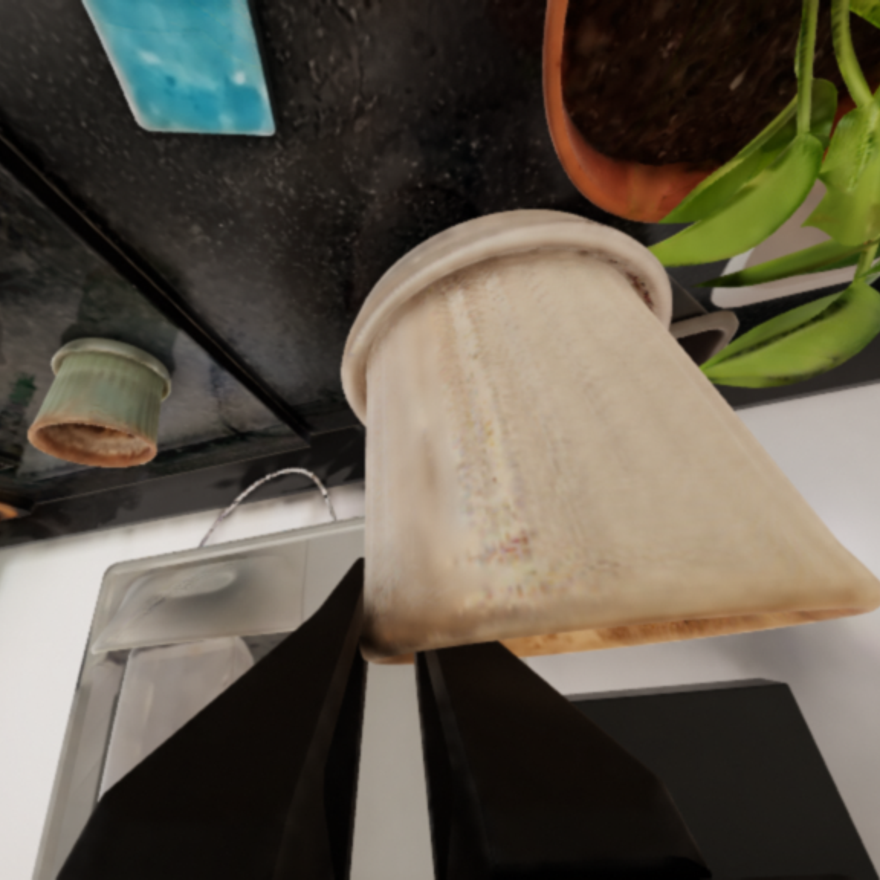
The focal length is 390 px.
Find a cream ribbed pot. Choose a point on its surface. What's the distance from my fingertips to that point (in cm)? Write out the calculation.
Where the fingertips would meet: at (390, 575), depth ~ 11.3 cm
Cream ribbed pot: at (492, 506), depth ~ 6.2 cm
Ahead = object depth - fingertip depth = 6.2 - 11.3 = -5.1 cm
Right of the fingertips ~ 1.8 cm
Down from the fingertips ~ -2.8 cm
Distance = sqrt(ahead**2 + right**2 + down**2) = sqrt((-5.1)**2 + 1.8**2 + (-2.8)**2) = 6.1 cm
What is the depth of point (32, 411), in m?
0.476
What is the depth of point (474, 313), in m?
0.087
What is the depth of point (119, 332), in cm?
37.9
